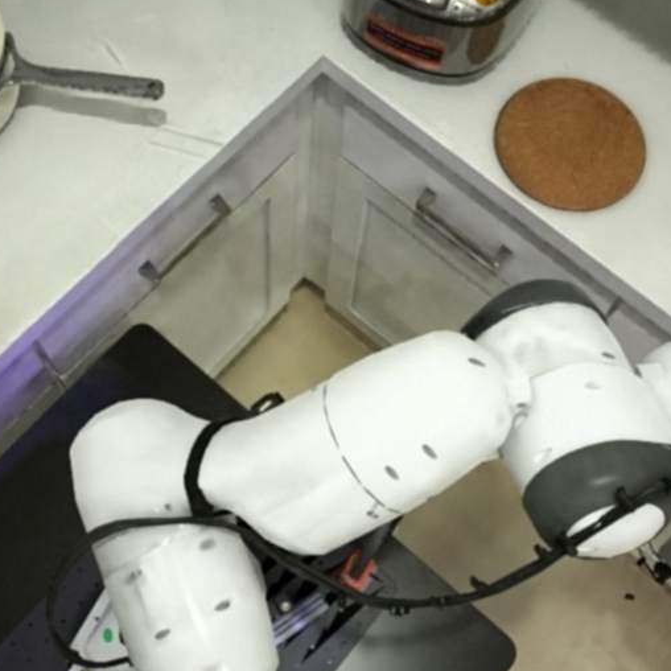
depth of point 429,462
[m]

Around 0.68 metres.

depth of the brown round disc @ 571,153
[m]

Around 1.21 metres.

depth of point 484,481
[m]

Around 2.03 metres.

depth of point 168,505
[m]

Around 0.75 metres.

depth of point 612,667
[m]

Around 1.92 metres.

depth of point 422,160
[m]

Around 1.32 metres.

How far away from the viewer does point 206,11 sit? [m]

The depth is 1.27 metres.

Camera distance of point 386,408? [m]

The camera is 0.67 metres from point 386,408.

